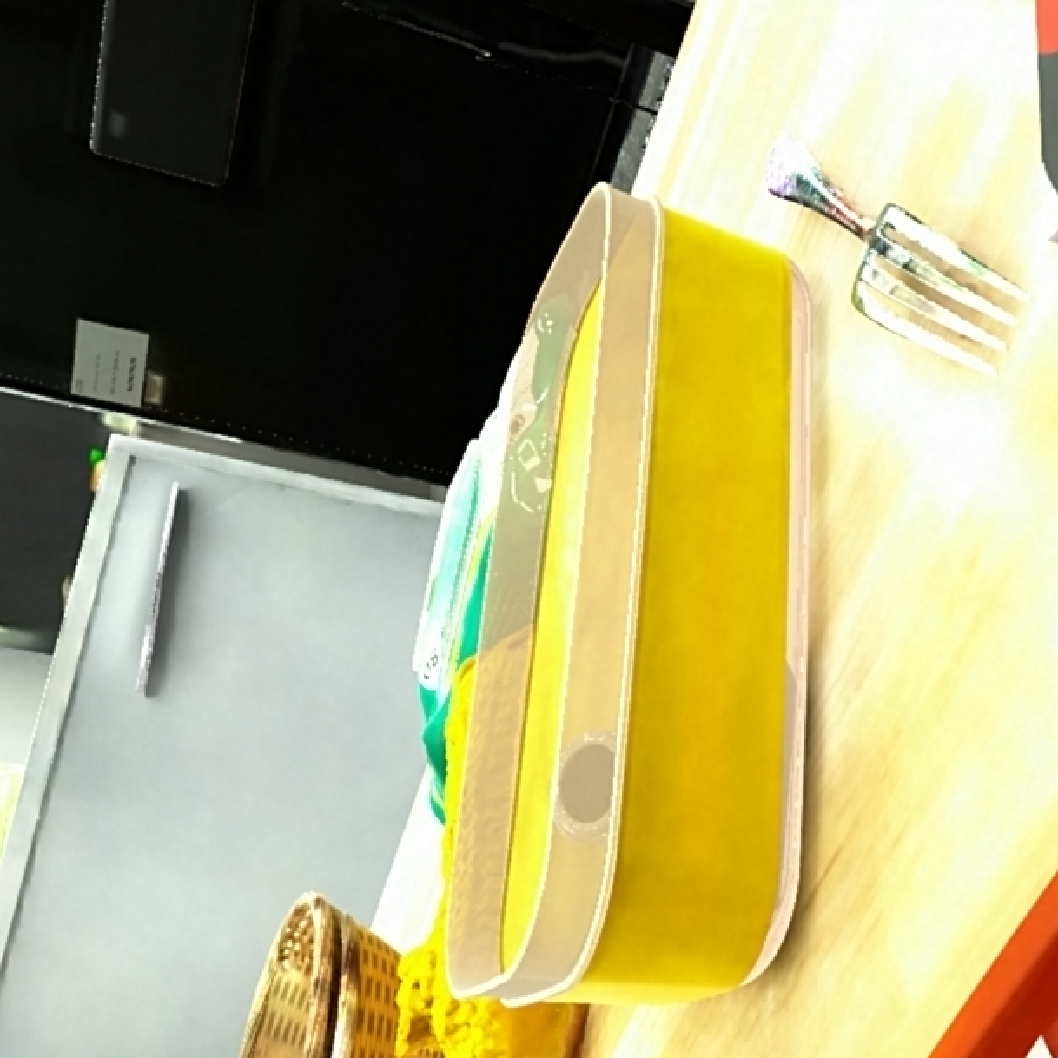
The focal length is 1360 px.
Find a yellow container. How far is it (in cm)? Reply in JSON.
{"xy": [697, 579], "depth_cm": 35.1}
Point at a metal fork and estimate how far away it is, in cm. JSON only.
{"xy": [793, 165], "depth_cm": 44.9}
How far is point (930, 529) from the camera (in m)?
0.320
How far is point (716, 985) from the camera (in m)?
0.341
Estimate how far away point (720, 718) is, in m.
0.340
